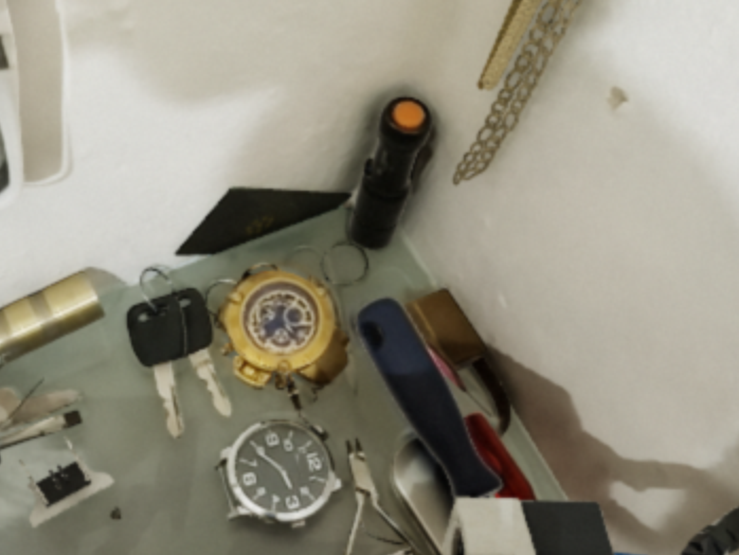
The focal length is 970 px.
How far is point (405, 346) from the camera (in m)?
0.402
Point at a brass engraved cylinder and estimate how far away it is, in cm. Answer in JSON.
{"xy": [26, 331], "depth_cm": 40.0}
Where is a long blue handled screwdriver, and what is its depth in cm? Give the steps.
Location: (433, 422)
Opposite edges: (402, 415), (450, 387)
Span in the image = sqrt((450 - 402)^2 + (415 - 387)^2) = 56 px
Actual span: about 2.3 cm
Distance from the camera = focal length * actual span / span in the image = 970 * 2.3 / 56 = 39.8 cm
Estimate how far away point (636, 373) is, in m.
0.335
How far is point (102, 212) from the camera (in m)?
0.382
